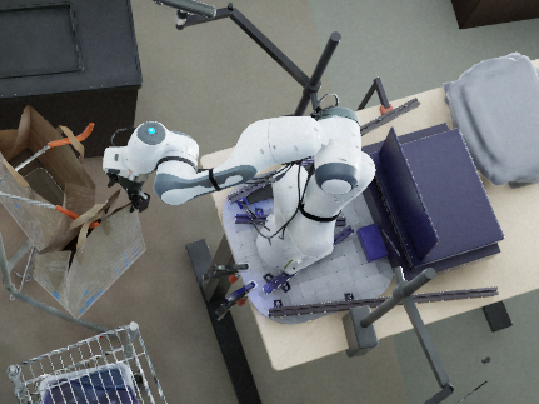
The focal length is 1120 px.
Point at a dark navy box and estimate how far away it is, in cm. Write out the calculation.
Position in the image: (444, 175)
Opposite edges: (411, 141), (458, 254)
Apparent span = √((458 - 411)² + (254 - 141)²) = 122 px
True span ≈ 36.0 cm
Depth = focal length × true span / apparent span = 1120 × 36.0 / 122 = 330.5 cm
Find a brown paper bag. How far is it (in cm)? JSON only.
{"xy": [74, 270], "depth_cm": 302.6}
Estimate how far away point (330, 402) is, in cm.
425.6
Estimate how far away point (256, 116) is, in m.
4.59
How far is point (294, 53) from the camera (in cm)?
468.3
